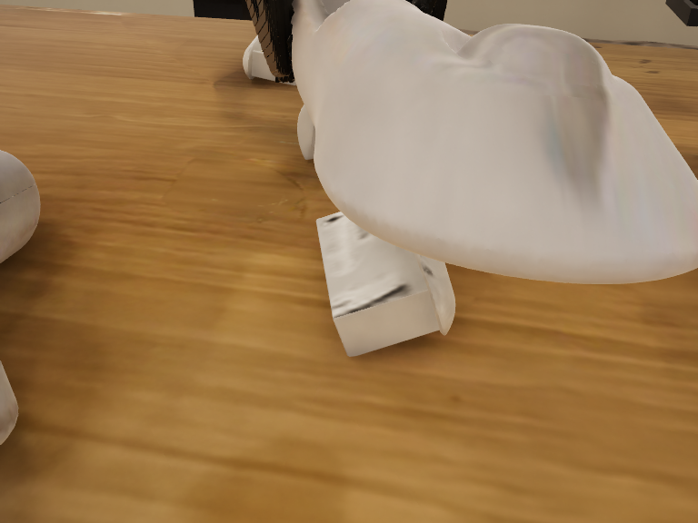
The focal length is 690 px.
Estimate the camera's range to the point at x=361, y=97. (Unit: cm) Answer in JSON. Answer: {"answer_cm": 11.8}
how far away is the white controller near x=510, y=192 from the camera in this shot
(Unit: cm) Answer in JSON. Answer: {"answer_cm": 10.2}
Which one is farther, camera-wise: the point at x=608, y=250 or the point at x=324, y=78? Answer in JSON. Answer: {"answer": "point at x=324, y=78"}
Where along the depth axis is the point at x=5, y=401, counting from the camera, in cm? Answer in JSON. Answer: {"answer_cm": 12.9}
How much is the distance from the white controller near x=510, y=192 to the point at x=629, y=164, in cm? Answer in JSON. Answer: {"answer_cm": 2.1}
Determine the distance from the point at x=5, y=401 to the point at x=608, y=250. (Unit: cm) Answer in JSON. Answer: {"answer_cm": 10.9}
What is the distance between the point at x=417, y=78 and the point at x=361, y=97, measured point to point, in cm? Answer in JSON. Answer: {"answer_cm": 1.1}
